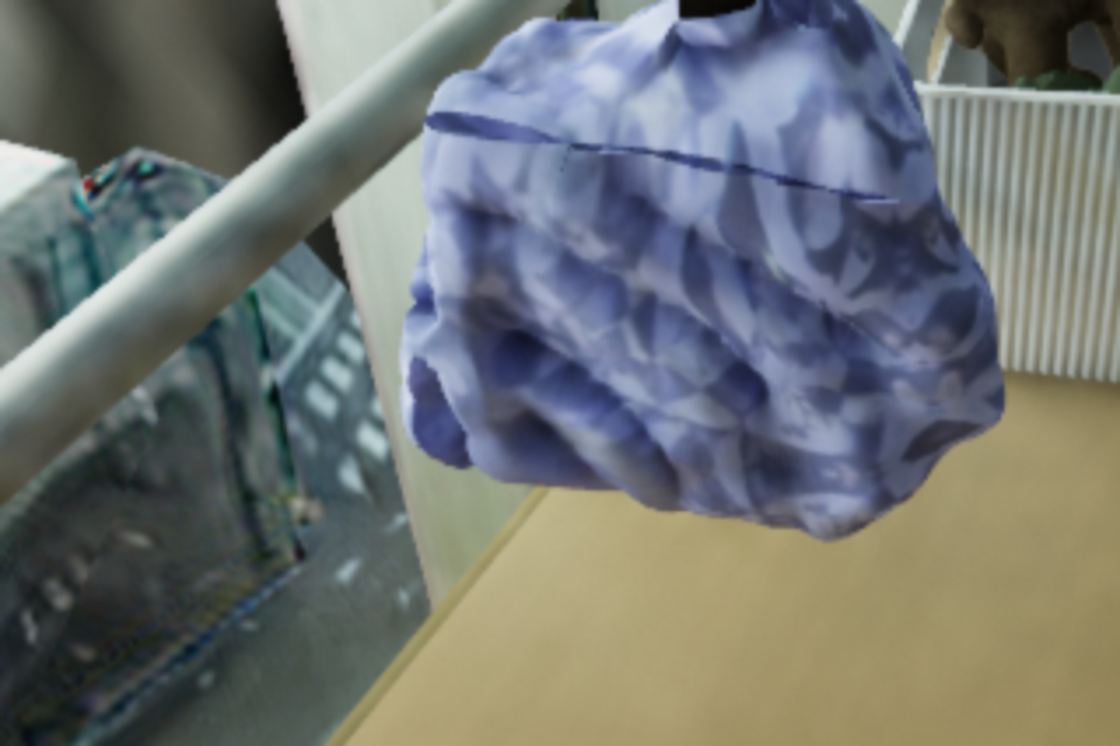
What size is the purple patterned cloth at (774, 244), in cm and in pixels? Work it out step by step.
Real size ≈ 16.0 cm
Edges: (427, 209), (979, 266)
Size in pixels = √((979 − 427)² + (266 − 209)²) = 555 px
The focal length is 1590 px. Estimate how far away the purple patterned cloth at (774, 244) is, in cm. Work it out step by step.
Distance from the camera = focal length × real size ÷ size in pixels = 1590 × 16.0 ÷ 555 = 45.8 cm
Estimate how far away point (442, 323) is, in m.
0.49
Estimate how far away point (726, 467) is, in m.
0.47
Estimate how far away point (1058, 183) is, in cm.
68.8
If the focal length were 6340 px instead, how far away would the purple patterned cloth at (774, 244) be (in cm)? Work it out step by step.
Distance from the camera = focal length × real size ÷ size in pixels = 6340 × 16.0 ÷ 555 = 182.8 cm
